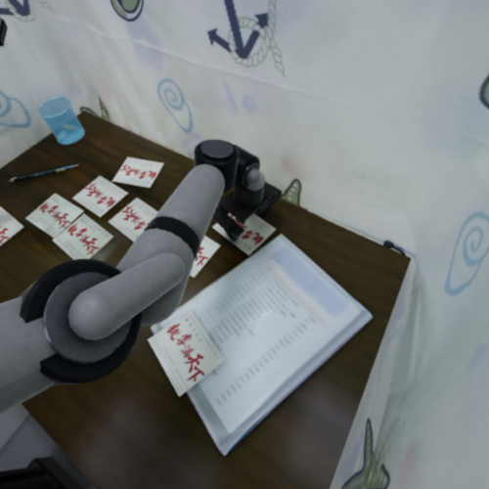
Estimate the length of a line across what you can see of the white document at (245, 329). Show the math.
Physical size ≈ 22.7 cm
Edge pixels: (206, 286), (298, 386)
Size in the image = √((298 − 206)² + (386 − 286)²) = 136 px
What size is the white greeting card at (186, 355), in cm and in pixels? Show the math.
Physical size ≈ 10.6 cm
Edge pixels: (167, 326), (202, 379)
Size in the image = √((202 − 167)² + (379 − 326)²) = 64 px
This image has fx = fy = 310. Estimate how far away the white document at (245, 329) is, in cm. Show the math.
Distance = focal length × physical size / size in the image = 310 × 22.7 / 136 = 51.7 cm
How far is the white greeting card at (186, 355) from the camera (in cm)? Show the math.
Distance = focal length × physical size / size in the image = 310 × 10.6 / 64 = 51.3 cm
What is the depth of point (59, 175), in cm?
80.5
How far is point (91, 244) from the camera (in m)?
0.670
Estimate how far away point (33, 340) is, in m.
0.193
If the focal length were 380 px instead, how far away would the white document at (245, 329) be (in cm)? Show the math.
Distance = focal length × physical size / size in the image = 380 × 22.7 / 136 = 63.4 cm
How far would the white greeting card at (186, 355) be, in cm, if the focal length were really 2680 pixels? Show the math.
Distance = focal length × physical size / size in the image = 2680 × 10.6 / 64 = 443.9 cm
